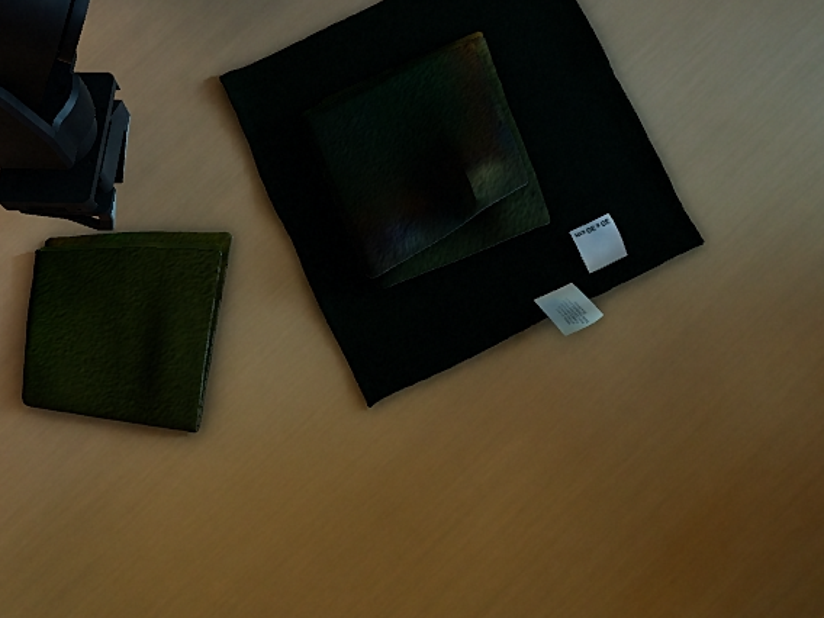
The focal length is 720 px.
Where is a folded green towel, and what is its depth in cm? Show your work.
Pixel: (126, 318)
Edges: (106, 419), (135, 232)
Size in pixels = √((135 − 106)² + (419 − 232)²) = 189 px
True size ≈ 15.8 cm
Distance from the camera = focal length × true size ÷ size in pixels = 720 × 15.8 ÷ 189 = 60.2 cm
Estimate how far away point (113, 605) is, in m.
0.58
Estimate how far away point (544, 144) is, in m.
0.60
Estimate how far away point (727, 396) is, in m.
0.57
